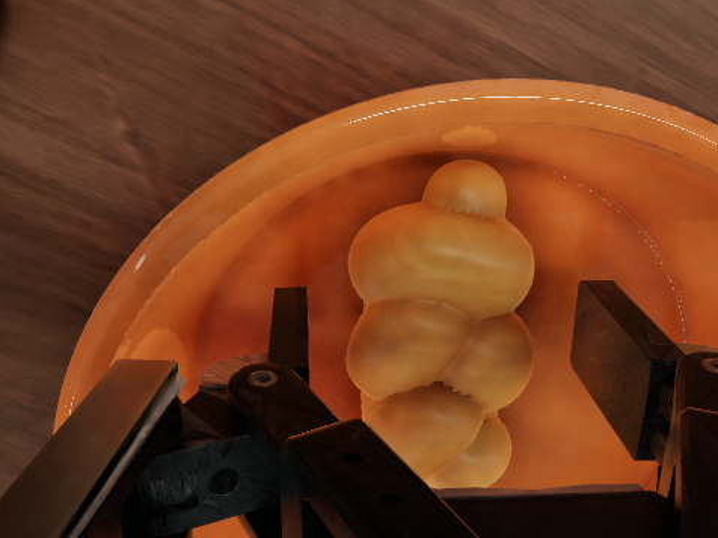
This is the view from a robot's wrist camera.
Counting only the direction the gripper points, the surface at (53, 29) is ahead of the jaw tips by 0.005 metres.
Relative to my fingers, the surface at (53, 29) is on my left.
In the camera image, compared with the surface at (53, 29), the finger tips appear lower.
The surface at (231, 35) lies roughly 0.075 metres from the fingertips.
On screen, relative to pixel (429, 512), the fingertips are higher.
